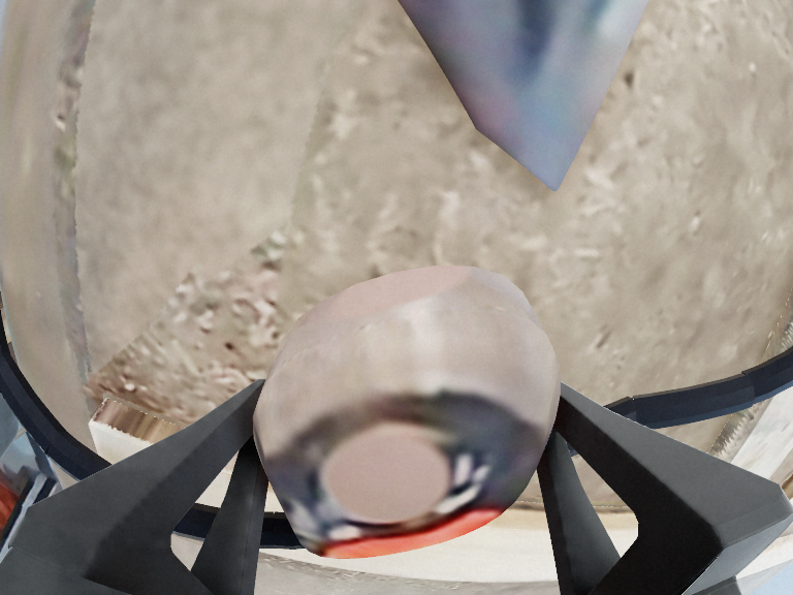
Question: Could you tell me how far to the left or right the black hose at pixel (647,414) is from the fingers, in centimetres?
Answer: 10 cm right, approximately.

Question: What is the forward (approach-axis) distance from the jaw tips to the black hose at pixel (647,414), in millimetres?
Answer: 8 mm along the approach axis.

